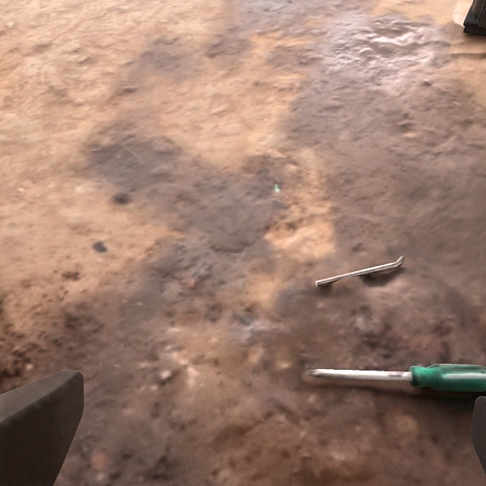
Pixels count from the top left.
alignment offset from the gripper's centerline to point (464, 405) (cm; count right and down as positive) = [14.9, 12.9]
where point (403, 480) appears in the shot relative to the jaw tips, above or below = below
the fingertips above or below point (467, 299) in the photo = below
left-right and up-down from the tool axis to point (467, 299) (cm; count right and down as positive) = [17.5, 7.1]
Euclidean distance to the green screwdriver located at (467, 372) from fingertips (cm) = 29.5
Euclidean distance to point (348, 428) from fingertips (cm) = 27.0
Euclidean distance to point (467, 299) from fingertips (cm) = 35.0
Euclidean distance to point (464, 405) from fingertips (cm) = 30.0
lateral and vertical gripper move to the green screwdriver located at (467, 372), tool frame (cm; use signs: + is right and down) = [15.0, 10.5]
